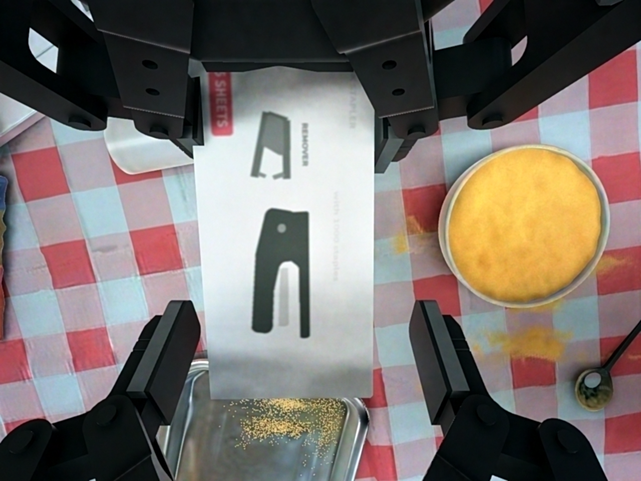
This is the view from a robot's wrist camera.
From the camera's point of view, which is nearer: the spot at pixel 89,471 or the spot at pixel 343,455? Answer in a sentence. Looking at the spot at pixel 89,471 and the spot at pixel 343,455, the camera sits closer to the spot at pixel 89,471.
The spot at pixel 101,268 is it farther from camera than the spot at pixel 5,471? Yep
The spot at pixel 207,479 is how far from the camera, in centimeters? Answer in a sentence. The distance from the camera to the spot at pixel 207,479 comes out to 32 cm.
